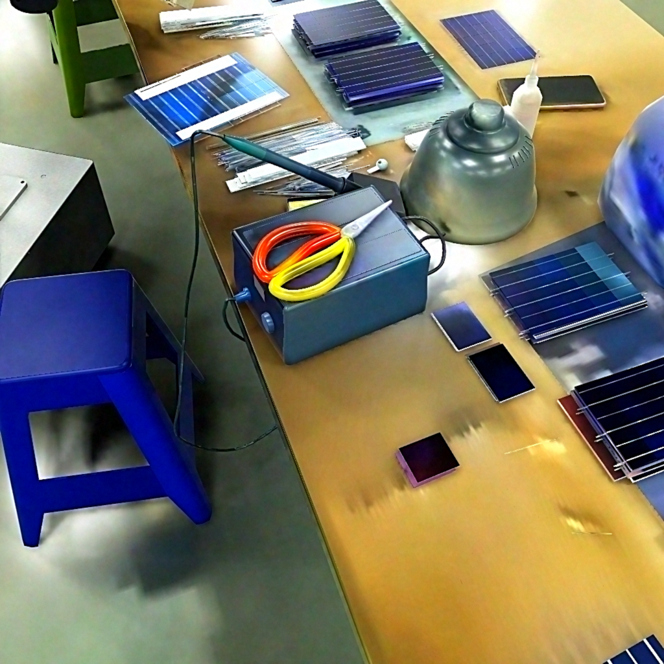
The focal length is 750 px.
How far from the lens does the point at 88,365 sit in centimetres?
123.9

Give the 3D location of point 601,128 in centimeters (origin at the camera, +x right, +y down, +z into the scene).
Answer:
(42.3, -31.9, 117.3)

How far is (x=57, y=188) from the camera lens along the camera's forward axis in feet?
5.78

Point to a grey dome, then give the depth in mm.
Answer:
[469, 154], 941 mm

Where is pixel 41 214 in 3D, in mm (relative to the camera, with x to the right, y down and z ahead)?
(-663, -267, 1706)

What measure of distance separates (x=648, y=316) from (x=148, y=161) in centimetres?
172.9

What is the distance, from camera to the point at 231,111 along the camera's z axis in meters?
1.19

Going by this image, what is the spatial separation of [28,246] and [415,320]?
1065 mm

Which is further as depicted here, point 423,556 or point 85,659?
point 85,659

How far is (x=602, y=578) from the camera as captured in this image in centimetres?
72.8

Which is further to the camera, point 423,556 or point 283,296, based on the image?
point 283,296

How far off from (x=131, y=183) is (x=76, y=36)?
1.592 ft

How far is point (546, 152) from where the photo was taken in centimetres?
113.5

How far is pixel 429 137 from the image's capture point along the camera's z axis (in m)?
0.98

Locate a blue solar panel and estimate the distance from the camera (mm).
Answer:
(209, 96), 1216 mm

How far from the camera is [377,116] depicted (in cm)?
118.7

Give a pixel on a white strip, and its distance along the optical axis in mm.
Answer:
(181, 13), 1343 mm

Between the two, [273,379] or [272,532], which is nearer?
[273,379]

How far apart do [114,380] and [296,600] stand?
1.870 ft

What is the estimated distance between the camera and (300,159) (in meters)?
1.10
